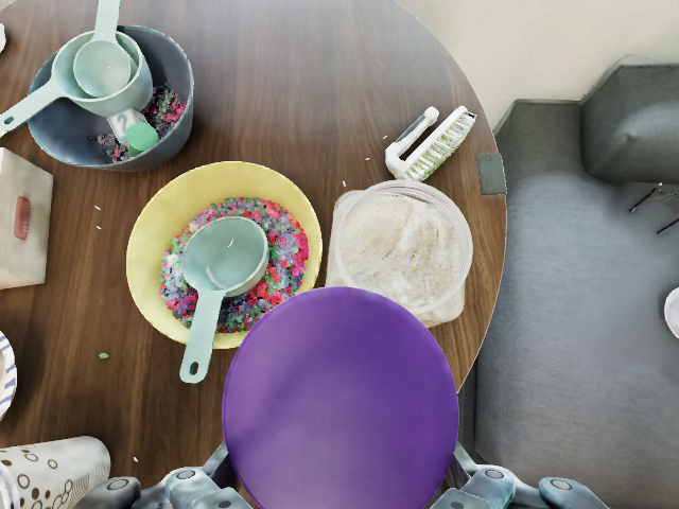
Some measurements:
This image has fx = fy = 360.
[INFO] depth to the colorful beads at 288,268 (inches): 14.0
[INFO] depth at the yellow bowl at 142,253 (inches): 13.1
[INFO] the teal scoop at 229,268 camera range (inches): 14.1
[INFO] nearer item, the surface at 518,41 vs the purple jar lid at 365,405: purple jar lid at 365,405
